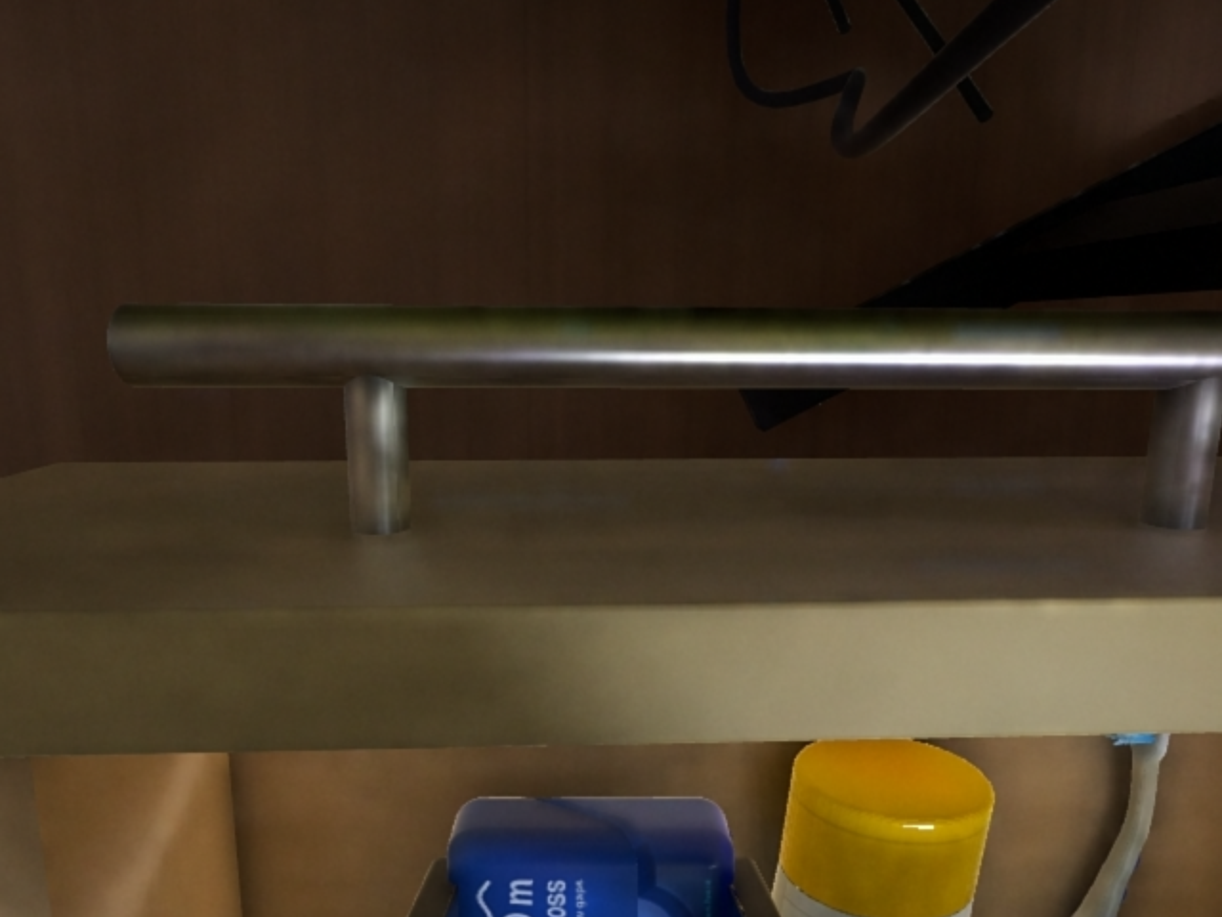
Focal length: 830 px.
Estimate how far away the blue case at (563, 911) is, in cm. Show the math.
Actual size ≈ 4.7 cm
Endpoints: (458, 911), (726, 911)
Size in pixels = 726 - 458 = 268 px
Depth = focal length * actual size / size in pixels = 830 * 4.7 / 268 = 14.6 cm
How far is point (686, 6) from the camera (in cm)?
80.1
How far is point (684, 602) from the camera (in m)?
0.10
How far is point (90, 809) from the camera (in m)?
0.14
